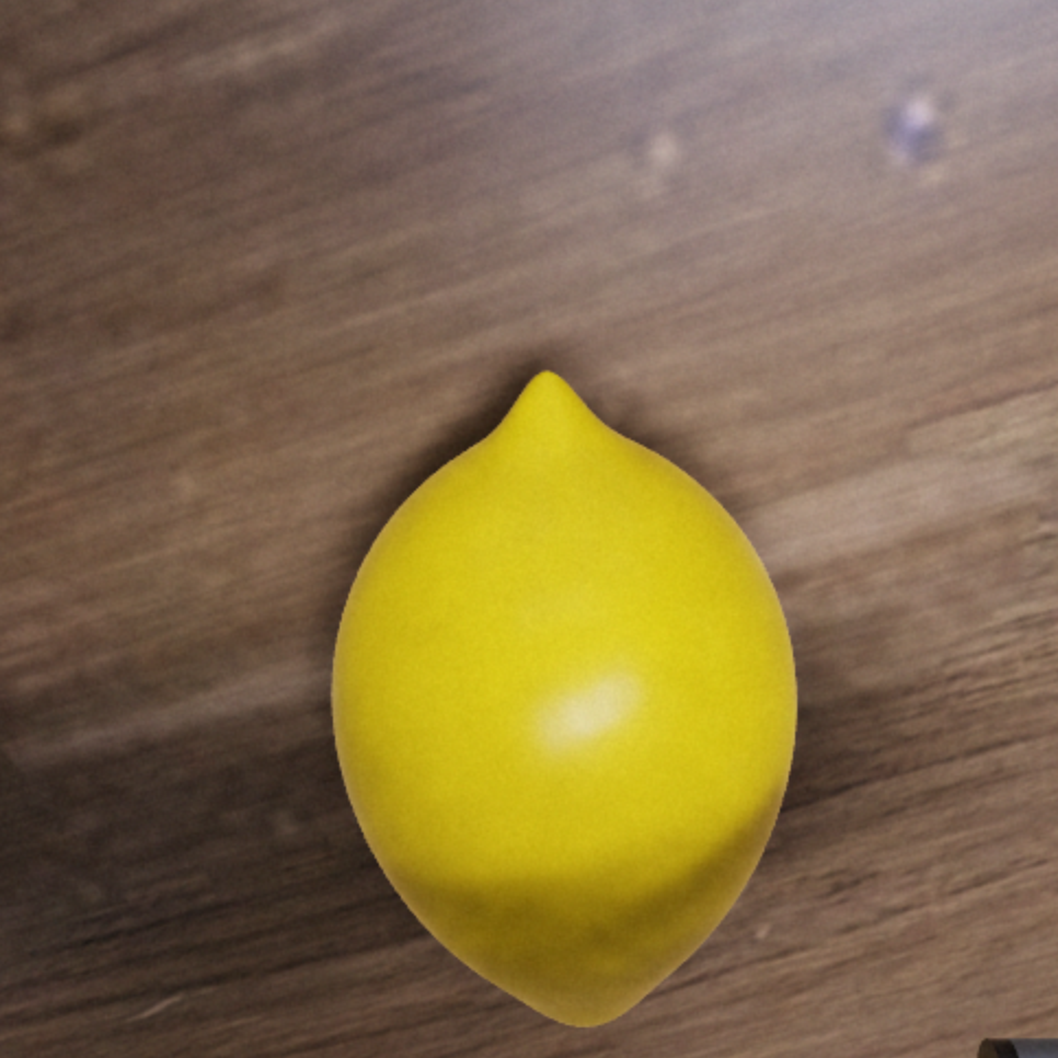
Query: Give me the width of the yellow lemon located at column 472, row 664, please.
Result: ~2.4 in
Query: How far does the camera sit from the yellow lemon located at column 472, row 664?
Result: ~5.3 in
